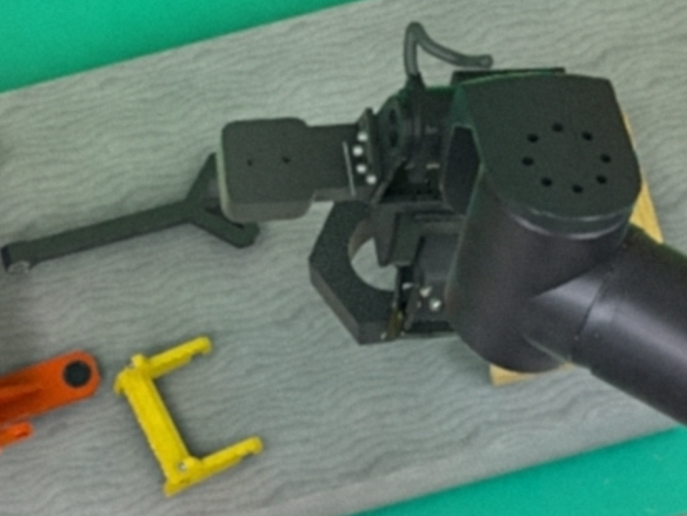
Operator: Pixel (571, 224) vs pixel (634, 455): is the first one nearer the camera?
Robot: Yes.
Operator: How far apart are the rocker at (162, 435) and pixel (160, 152) in real space, point to point? Roughly is fine.
Robot: 0.2 m.
Operator: Let me know the depth of the rocker at (162, 435). Roughly is fine.
Robot: 1.7 m.
Operator: distance the handle at (247, 237) and pixel (571, 224)
Roughly is fine.
Robot: 0.5 m.
